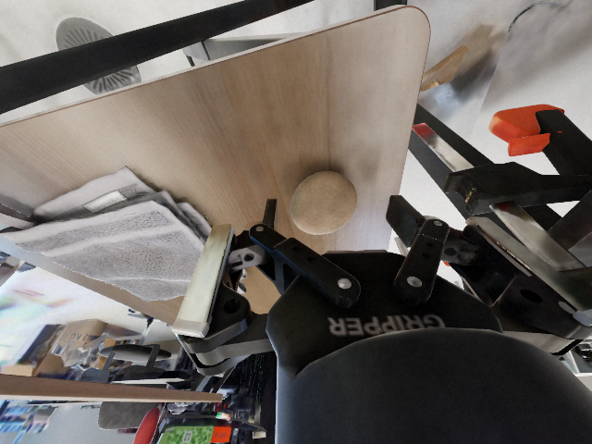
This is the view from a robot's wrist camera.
> what's the real distance the grey towel seen at (97,228) to the point at (533,184)
No need to be exact.
38 cm
> what's the real distance the point at (283,124) to the point at (326,212)
No need to be exact.
7 cm
> what's the real distance the point at (80,389) to the point at (462,121)
No need to be exact.
126 cm
